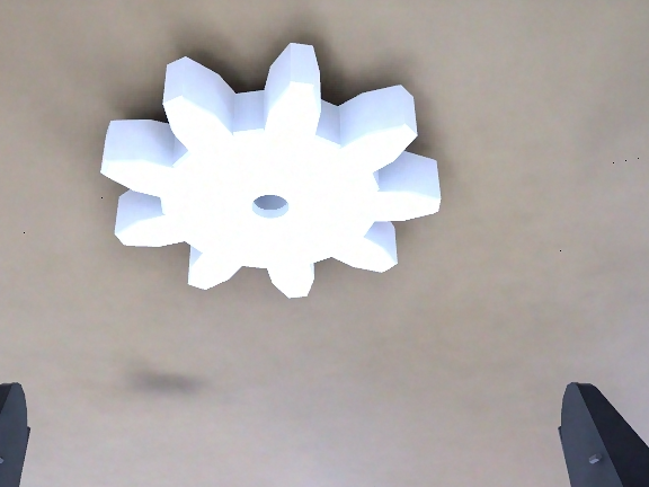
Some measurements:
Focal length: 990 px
- i need the depth for point column 638, row 288
- About 12.4 centimeters.
- Next, the distance between point column 620, row 115 and point column 513, row 132.
- About 1.0 centimeters.
- What is the depth separation between point column 620, row 115 and point column 397, row 415, the farther of the two?
- About 5.1 centimeters.
- what is distance of point column 267, row 291 to the camera
- About 12.3 centimeters.
- Where along the depth axis is point column 562, row 207, counting from the camera?
- About 11.1 centimeters.
- Quick one: depth of point column 513, row 132?
- About 10.1 centimeters.
- How far is point column 397, row 415 to point column 508, row 158?
- About 5.9 centimeters.
- Report the depth value at point column 508, row 158.
- About 10.4 centimeters.
